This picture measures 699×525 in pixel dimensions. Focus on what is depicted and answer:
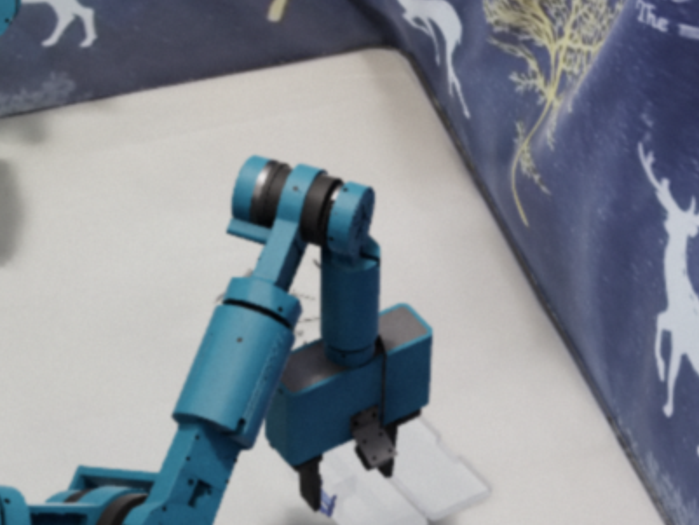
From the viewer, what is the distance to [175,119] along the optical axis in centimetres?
275.2

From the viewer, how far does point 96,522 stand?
6.397 feet

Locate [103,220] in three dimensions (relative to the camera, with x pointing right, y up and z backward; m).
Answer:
(-0.251, 0.043, -2.619)

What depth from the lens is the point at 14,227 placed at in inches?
102.88

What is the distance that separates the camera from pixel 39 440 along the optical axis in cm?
236.7

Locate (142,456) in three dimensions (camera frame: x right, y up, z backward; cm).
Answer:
(-19.0, -17.7, -234.8)

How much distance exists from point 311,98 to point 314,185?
0.783 m

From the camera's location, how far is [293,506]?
2.293 m

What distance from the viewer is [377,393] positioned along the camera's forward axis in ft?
6.988

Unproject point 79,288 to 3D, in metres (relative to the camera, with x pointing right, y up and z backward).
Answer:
(-0.267, -0.026, -2.536)

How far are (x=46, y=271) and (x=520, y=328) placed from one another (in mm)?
476

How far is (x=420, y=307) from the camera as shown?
8.210ft

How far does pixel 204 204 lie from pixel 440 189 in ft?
0.793

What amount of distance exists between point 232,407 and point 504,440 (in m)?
0.476

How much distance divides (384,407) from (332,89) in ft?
2.362

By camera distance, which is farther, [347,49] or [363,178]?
[347,49]

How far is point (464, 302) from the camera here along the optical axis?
250.7cm

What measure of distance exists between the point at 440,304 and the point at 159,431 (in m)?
0.317

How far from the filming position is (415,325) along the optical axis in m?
2.134
